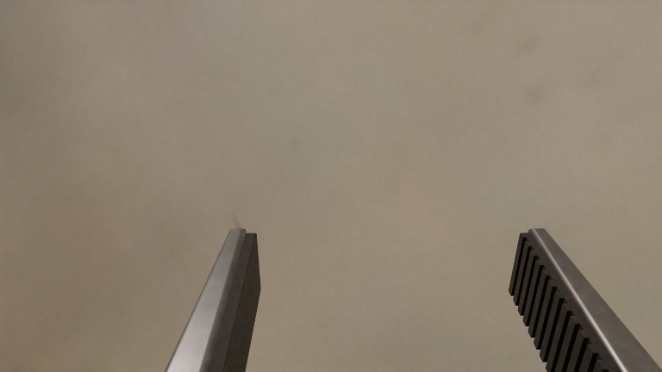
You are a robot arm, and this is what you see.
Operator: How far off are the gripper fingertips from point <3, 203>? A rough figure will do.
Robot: 13 in
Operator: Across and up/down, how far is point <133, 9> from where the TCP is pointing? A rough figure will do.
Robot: 6 in to the left and 1 in up
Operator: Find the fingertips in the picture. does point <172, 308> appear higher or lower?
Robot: lower
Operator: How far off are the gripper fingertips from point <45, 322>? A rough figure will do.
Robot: 12 in
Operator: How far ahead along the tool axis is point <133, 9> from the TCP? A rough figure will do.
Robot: 10 in
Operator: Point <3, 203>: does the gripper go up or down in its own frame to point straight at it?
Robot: down
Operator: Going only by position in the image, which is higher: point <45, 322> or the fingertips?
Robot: the fingertips
